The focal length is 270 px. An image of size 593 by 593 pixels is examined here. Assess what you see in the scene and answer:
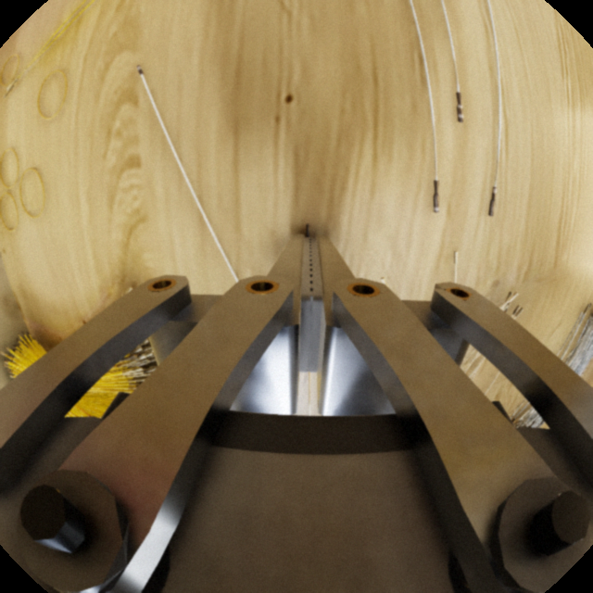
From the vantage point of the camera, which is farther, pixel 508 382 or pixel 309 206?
pixel 508 382

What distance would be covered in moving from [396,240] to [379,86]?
0.209 ft

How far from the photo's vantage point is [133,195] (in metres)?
0.097

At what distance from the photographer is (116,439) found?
17 mm

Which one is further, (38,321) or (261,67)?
(38,321)

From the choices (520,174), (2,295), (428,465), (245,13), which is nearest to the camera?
(428,465)

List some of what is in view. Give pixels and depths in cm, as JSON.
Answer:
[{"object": "white wire", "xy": [494, 191], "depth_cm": 8.8}]

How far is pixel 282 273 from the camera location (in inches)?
2.55

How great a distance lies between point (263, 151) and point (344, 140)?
3.1 centimetres

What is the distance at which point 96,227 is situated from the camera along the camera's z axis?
0.104 meters

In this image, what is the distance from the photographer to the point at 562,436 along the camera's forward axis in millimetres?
17

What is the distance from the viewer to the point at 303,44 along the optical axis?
0.069 meters

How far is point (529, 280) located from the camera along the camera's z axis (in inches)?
4.23

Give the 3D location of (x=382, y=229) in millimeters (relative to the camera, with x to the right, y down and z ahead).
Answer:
(35, -27, 102)

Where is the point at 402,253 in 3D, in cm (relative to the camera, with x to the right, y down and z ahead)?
(4.5, -1.8, 10.6)

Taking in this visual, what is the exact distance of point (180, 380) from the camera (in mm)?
25

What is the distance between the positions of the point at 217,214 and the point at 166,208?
0.024m

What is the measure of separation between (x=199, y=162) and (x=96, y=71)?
0.081 m
